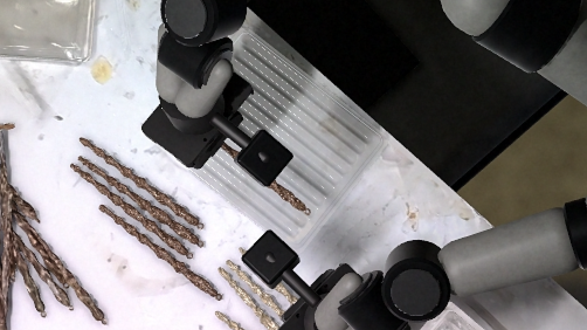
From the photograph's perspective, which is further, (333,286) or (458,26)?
(333,286)

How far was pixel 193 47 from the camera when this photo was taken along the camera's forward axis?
7.912 feet

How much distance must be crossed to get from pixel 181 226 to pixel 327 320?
0.855ft

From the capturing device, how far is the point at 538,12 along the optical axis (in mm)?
2227

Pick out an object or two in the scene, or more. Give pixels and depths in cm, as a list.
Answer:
- clear plastic case lid (50, 29): 266.2 cm

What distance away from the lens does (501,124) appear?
126.97 inches

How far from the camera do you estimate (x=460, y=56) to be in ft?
10.585

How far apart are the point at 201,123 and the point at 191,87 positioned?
57 millimetres

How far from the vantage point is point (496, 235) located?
7.769ft

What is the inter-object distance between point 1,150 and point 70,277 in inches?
5.90

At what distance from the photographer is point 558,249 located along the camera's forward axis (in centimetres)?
234.8

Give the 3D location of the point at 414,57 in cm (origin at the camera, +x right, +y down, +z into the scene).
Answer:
(15.1, -13.3, 321.8)

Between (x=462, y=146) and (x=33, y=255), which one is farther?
(x=462, y=146)

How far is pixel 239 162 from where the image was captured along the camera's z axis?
248.6 centimetres

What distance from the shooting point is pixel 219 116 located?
2.496 metres

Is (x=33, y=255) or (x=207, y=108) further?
(x=33, y=255)

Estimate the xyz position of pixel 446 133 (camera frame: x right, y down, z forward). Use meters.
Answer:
(0.190, -0.039, 3.211)

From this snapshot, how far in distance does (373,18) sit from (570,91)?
962 millimetres
